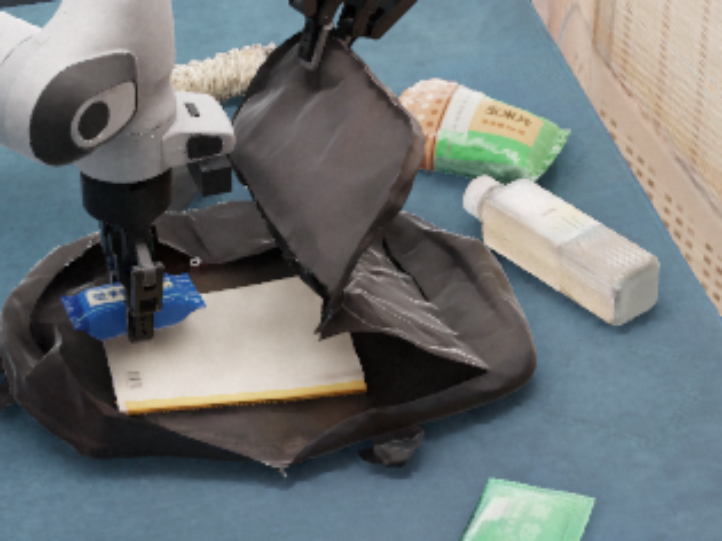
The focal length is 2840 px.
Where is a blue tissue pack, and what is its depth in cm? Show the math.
Location: (106, 319)
Endpoints: (90, 289), (103, 338)
Span in the image = √((103 − 90)² + (338 − 289)²) = 51 px
Physical span ≈ 4.5 cm
Depth = focal length × physical span / span in the image = 2840 × 4.5 / 51 = 250.6 cm
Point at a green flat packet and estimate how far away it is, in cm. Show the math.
Location: (523, 519)
Endpoints: (472, 514), (579, 538)
Span in the image = √((579 − 472)² + (538 − 514)²) = 110 px
Physical span ≈ 8.6 cm
Depth = focal length × physical span / span in the image = 2840 × 8.6 / 110 = 222.0 cm
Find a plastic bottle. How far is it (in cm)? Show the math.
Location: (576, 237)
Endpoints: (481, 195), (655, 304)
Span in the image = √((655 − 481)² + (304 − 195)²) = 205 px
Physical span ≈ 18.2 cm
Depth = focal length × physical span / span in the image = 2840 × 18.2 / 205 = 252.1 cm
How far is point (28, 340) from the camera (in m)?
2.387
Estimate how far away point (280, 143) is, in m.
2.331
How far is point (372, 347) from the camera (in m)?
2.421
